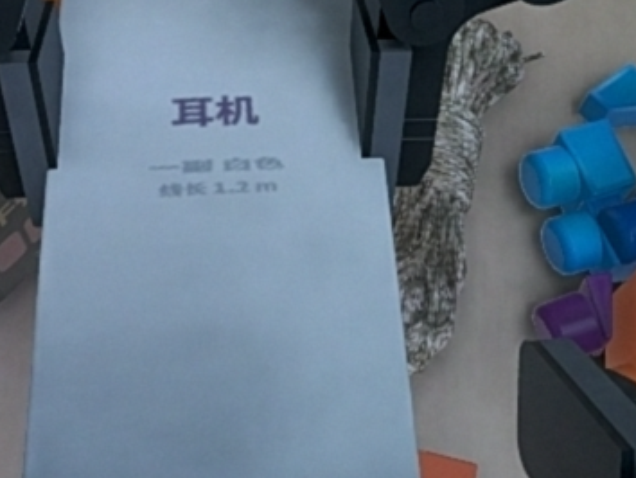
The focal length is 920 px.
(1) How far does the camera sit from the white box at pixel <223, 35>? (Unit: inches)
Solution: 6.7 inches
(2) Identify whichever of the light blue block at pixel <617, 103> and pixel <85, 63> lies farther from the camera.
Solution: the light blue block at pixel <617, 103>
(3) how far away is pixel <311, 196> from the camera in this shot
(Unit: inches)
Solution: 6.2 inches
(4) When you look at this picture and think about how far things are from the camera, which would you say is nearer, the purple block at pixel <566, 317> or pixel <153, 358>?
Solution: pixel <153, 358>
